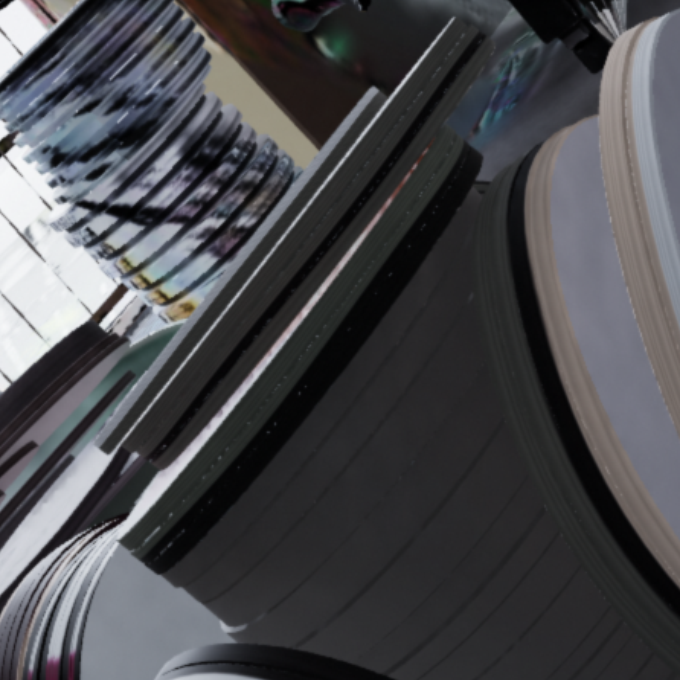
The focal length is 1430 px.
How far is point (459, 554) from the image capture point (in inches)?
17.66

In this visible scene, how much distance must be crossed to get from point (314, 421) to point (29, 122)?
3.577 ft

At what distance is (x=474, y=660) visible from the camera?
0.462 metres

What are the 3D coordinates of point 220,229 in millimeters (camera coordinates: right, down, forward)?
(-122, -113, 1466)

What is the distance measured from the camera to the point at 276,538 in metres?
0.446

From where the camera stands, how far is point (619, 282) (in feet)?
1.412

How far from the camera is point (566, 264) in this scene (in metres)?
0.410

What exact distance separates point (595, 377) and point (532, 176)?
7.8 centimetres

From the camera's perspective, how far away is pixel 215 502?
41.7 centimetres

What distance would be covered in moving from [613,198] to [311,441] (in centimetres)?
12.4

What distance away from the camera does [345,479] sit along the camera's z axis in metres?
0.437

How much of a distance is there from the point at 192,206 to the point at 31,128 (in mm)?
176

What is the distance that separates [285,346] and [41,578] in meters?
0.268

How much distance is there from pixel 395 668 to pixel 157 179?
1044 millimetres

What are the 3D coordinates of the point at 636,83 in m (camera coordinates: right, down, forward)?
(0.081, -0.070, 0.384)

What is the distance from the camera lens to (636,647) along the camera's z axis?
47.1 centimetres

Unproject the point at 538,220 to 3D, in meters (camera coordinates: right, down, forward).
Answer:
(0.059, -0.035, 0.419)

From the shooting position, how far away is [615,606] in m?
0.400
